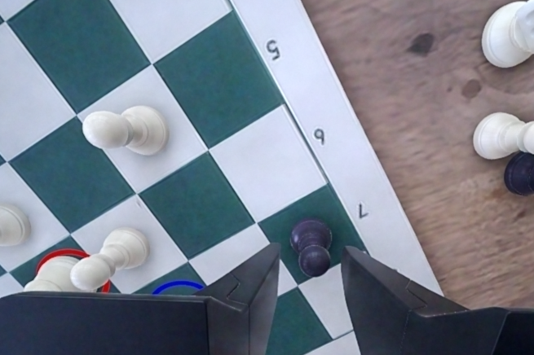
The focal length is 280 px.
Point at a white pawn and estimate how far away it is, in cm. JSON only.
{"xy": [99, 128], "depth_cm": 8.7}
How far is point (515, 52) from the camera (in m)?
0.108
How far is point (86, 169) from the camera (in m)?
0.121
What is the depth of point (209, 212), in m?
0.128
